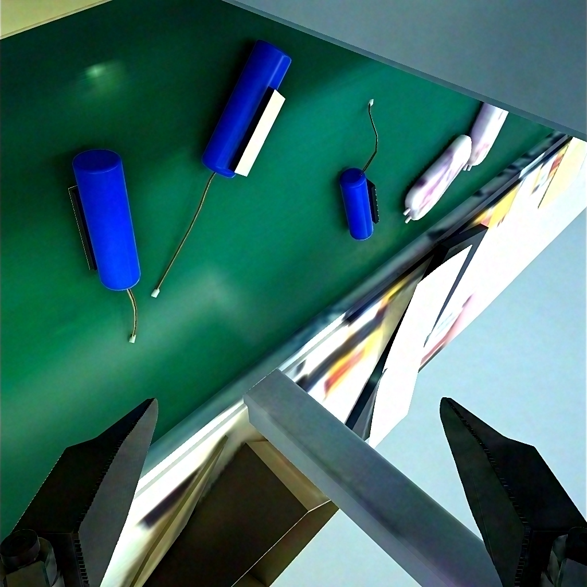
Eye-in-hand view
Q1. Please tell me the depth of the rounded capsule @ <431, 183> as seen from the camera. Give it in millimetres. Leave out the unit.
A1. 465

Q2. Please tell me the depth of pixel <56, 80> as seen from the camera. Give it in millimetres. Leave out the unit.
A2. 199

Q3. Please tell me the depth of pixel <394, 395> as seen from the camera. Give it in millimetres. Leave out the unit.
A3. 687

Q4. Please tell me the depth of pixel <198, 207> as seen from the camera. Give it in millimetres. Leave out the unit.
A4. 291

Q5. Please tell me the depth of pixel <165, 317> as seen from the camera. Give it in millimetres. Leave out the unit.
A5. 320

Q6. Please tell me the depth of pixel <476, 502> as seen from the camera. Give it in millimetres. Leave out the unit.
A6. 128

